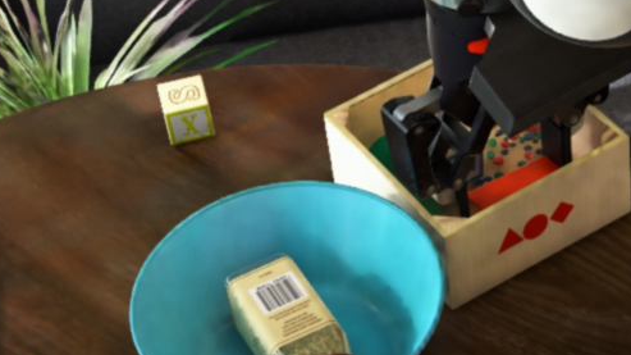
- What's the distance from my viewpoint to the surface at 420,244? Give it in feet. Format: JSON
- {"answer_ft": 3.9}
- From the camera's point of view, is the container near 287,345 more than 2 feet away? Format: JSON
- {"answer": true}
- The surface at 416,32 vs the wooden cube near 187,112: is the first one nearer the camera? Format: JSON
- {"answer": false}
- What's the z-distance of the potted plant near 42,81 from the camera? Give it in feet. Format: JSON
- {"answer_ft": 6.6}
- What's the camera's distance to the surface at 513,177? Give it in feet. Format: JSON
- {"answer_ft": 4.1}
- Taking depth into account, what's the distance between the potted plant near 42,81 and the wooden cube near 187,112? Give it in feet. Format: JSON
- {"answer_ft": 2.3}
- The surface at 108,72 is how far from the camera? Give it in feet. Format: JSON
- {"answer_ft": 6.9}
